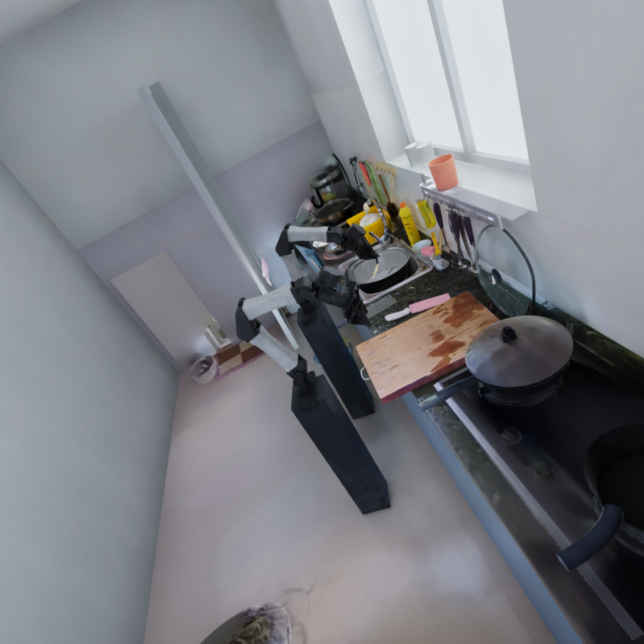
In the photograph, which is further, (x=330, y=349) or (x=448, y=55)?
(x=330, y=349)

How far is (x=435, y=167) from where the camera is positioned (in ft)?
5.033

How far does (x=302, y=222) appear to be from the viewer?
9.777ft

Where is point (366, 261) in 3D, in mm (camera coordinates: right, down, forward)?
(251, -344, 2339)

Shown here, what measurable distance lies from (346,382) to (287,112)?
2.107 m

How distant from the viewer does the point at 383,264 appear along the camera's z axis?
2.341 m

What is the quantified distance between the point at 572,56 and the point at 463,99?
0.811 meters

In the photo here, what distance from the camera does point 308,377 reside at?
1.681m

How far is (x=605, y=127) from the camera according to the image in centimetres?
82.6

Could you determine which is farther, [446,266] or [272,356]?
[446,266]

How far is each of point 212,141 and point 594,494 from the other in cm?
313.3

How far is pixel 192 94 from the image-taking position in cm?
292.1

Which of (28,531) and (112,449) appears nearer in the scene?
(28,531)

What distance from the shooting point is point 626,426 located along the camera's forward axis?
34.99 inches

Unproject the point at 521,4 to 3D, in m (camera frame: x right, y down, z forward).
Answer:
(0.420, -0.669, 0.872)

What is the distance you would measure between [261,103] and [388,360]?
241.1 centimetres

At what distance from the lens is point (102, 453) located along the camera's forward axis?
2325 millimetres
